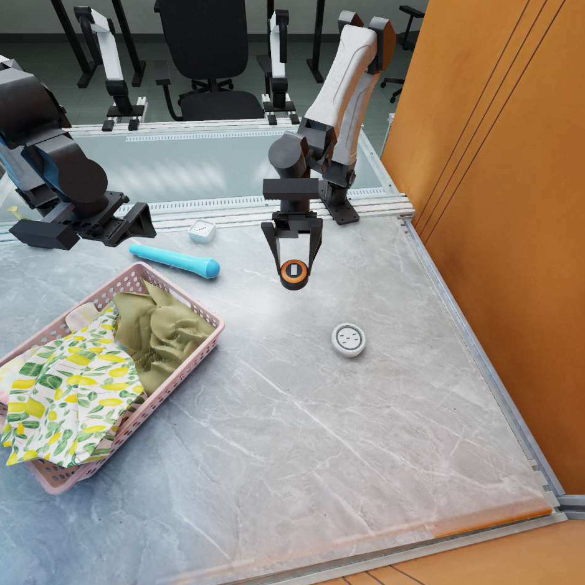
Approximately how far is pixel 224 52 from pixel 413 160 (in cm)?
156.1

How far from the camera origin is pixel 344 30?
21.30 inches

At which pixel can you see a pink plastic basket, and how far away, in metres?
[44, 477], 0.420 metres

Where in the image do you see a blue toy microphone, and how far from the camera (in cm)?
[204,264], 69.0 cm

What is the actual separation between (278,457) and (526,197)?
0.645 m

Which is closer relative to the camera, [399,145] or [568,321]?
[568,321]

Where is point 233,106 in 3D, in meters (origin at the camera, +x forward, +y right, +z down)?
(1.821, -0.360, -1.141)

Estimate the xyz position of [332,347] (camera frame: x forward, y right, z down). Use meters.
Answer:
(0.638, 0.085, 0.118)

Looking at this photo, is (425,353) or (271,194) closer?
(271,194)

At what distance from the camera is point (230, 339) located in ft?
2.093

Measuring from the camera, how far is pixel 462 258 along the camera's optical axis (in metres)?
0.731

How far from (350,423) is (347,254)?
0.419 meters

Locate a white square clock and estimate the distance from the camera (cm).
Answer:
(196, 230), 78.6 cm

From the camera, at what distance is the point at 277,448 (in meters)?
0.525

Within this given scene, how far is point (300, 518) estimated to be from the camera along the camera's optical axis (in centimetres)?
47.2

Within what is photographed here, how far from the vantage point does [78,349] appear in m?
0.490

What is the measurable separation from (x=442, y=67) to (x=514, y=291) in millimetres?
569

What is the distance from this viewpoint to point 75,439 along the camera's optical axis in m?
0.394

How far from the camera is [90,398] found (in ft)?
1.399

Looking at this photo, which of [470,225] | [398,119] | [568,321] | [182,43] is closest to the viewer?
[568,321]
